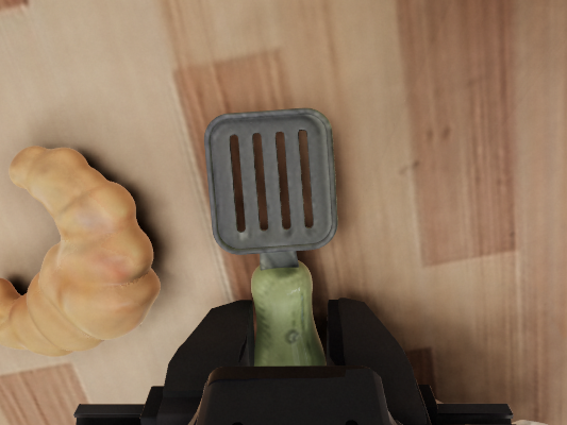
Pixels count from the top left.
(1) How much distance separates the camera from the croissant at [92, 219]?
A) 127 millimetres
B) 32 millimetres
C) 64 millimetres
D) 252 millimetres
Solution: A
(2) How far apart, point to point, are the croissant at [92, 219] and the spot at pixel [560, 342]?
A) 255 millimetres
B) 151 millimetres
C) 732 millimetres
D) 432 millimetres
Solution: B
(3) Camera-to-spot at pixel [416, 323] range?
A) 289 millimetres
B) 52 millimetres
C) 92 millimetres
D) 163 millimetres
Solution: D
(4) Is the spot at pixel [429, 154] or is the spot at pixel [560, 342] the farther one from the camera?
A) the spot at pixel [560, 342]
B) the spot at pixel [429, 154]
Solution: A
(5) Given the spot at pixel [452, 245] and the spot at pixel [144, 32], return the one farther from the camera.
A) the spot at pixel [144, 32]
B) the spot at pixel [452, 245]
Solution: B
